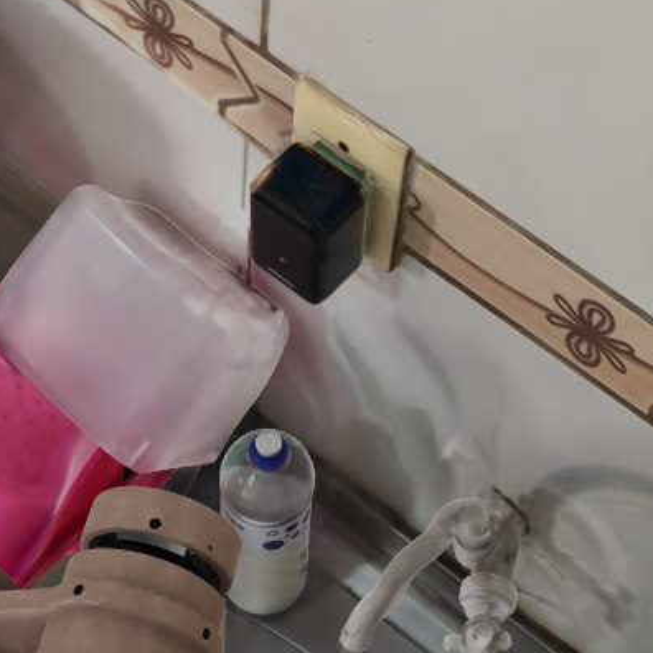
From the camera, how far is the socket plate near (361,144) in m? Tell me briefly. About 1.16 meters from the camera.
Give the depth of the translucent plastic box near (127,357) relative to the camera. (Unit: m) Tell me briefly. 1.31 meters from the camera.
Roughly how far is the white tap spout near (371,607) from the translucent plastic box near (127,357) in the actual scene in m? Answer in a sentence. It comes to 0.25 meters.
